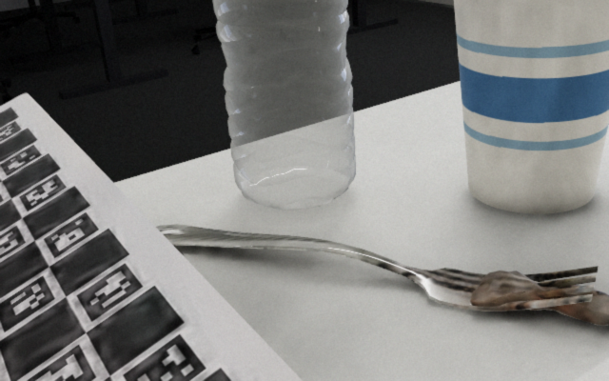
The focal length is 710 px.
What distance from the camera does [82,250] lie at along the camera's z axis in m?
0.21

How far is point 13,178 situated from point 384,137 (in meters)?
0.25

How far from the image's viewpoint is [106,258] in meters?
0.20

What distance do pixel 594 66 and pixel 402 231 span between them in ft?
0.37

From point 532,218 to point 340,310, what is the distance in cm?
11.6

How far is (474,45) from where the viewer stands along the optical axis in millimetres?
323

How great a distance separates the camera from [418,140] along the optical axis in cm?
44.5

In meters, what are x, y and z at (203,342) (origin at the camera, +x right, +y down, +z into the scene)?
(-0.022, 0.033, 0.156)

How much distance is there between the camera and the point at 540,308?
0.27 meters

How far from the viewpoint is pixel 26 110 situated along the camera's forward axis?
326mm

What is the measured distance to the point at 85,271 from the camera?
197 millimetres

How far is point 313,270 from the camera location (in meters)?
0.31

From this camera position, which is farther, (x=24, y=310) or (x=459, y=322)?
(x=459, y=322)

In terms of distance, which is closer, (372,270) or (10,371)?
(10,371)

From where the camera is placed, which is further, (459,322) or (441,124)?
(441,124)

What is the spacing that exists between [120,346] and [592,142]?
24.8 centimetres

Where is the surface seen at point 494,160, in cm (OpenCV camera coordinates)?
(9.1, -1.4, 34.0)
